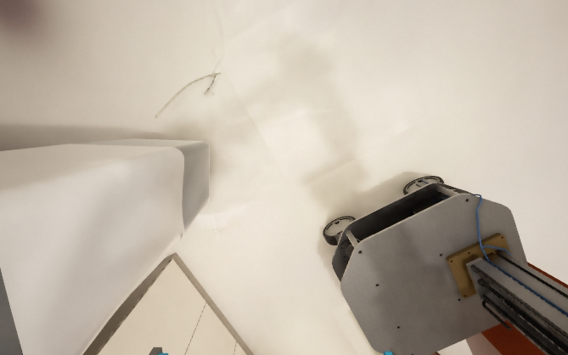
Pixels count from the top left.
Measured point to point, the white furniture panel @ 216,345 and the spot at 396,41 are 1518 mm apart.
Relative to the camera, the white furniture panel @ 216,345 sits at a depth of 1107 mm.
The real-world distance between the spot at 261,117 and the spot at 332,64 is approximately 366 mm.
